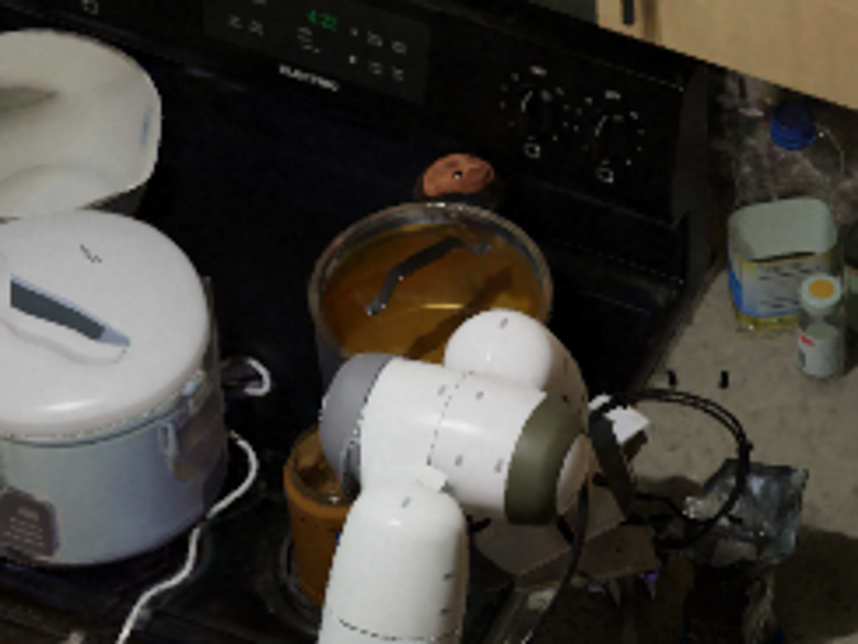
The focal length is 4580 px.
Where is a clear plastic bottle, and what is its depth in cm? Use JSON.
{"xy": [793, 187], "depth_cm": 438.9}
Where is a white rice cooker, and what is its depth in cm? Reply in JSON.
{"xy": [113, 477], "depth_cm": 415.7}
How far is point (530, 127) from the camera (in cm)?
436.0
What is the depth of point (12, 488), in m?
4.15
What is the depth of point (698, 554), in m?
4.24
